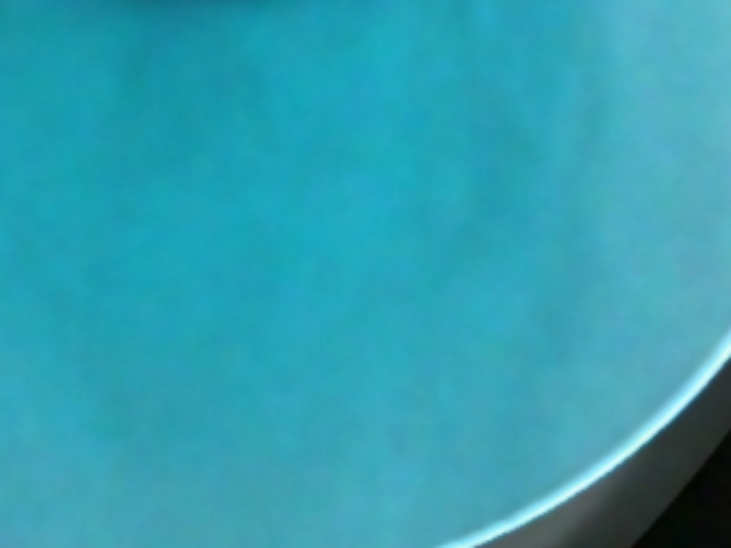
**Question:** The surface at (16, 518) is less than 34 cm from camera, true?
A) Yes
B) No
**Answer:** A) Yes

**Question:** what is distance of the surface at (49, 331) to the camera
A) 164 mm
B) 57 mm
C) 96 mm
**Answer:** A) 164 mm

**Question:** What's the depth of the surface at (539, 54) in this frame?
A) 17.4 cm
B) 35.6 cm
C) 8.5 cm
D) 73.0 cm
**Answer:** A) 17.4 cm

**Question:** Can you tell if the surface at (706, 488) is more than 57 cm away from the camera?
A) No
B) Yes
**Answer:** A) No

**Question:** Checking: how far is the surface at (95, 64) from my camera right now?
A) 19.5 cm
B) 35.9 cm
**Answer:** A) 19.5 cm

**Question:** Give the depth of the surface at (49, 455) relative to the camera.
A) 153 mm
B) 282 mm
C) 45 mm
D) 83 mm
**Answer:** A) 153 mm

